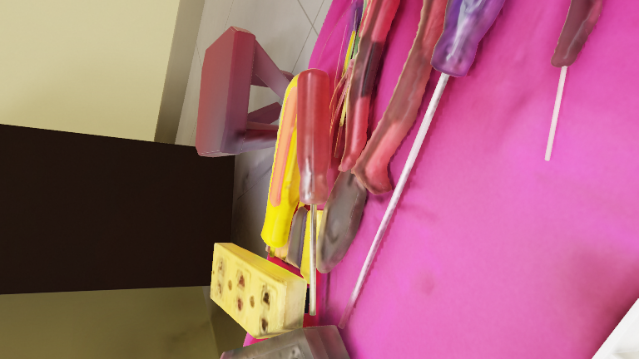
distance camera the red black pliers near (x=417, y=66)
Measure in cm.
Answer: around 19.1 cm
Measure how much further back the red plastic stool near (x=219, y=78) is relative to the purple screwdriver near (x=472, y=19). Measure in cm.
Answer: around 76.2 cm
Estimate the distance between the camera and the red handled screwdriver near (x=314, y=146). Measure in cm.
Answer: around 23.0 cm
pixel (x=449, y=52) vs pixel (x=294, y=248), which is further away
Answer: pixel (x=294, y=248)
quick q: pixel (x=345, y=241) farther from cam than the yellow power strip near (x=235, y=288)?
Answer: no
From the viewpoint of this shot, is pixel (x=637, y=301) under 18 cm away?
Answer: yes
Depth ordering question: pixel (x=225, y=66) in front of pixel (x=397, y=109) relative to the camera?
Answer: no
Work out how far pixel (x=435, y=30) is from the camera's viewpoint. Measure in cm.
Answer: around 18.4 cm
